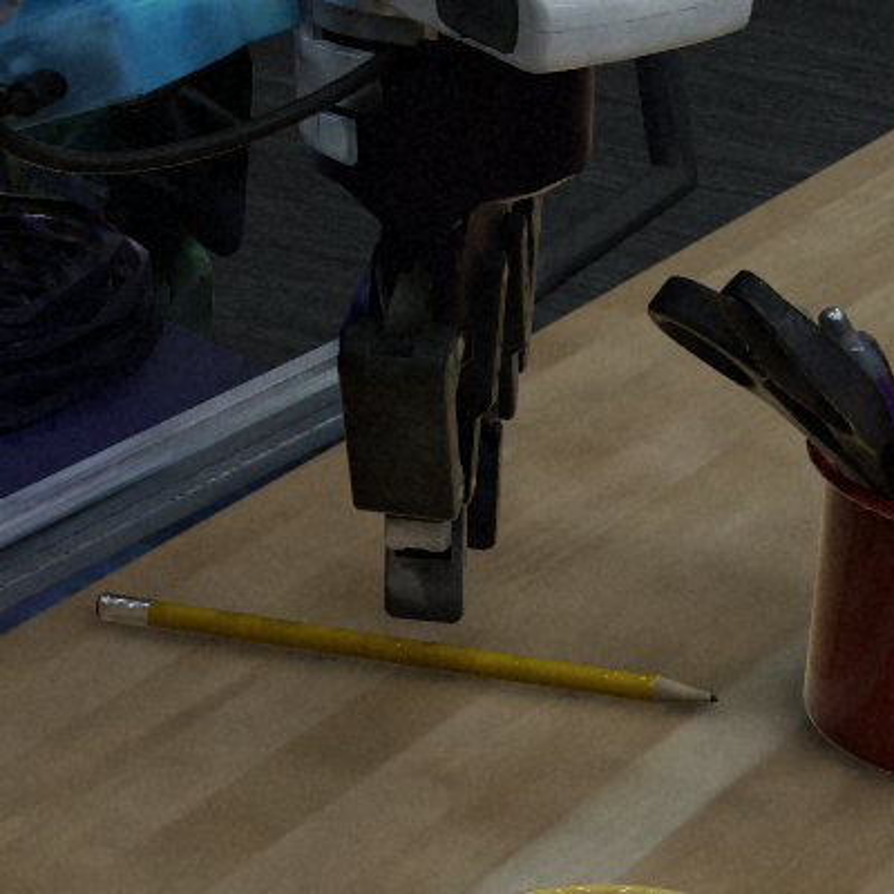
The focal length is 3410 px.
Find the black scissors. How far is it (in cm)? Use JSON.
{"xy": [761, 336], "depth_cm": 83.6}
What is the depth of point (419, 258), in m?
0.864
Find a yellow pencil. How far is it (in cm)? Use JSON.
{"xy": [662, 689], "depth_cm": 93.6}
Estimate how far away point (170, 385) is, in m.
1.313
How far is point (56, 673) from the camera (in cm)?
93.0
